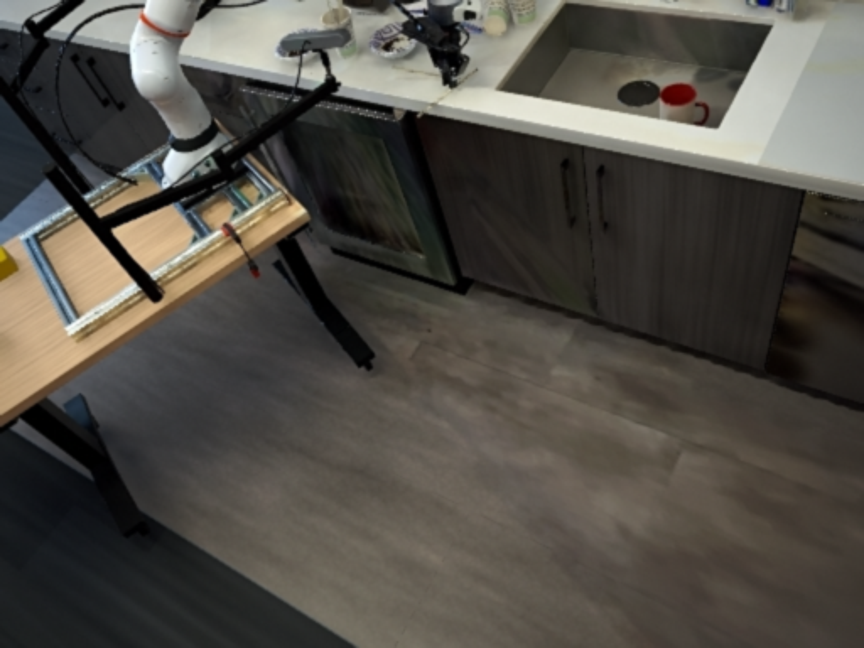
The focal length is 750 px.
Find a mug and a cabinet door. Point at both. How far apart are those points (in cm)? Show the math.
Mug: at (675, 103), depth ≈ 191.1 cm
Cabinet door: at (726, 240), depth ≈ 180.0 cm
Difference in the image plane ≈ 36.8 cm
Depth difference = 191.1 - 180.0 = 11.1 cm
Straight-line distance = √(difference in the image plane² + depth difference²) = √(36.8² + 11.1²) = 38.4 cm
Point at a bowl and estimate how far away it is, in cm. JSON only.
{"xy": [390, 32], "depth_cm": 215.6}
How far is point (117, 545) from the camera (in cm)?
238.8
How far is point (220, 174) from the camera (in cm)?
168.6
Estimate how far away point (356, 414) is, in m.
2.47
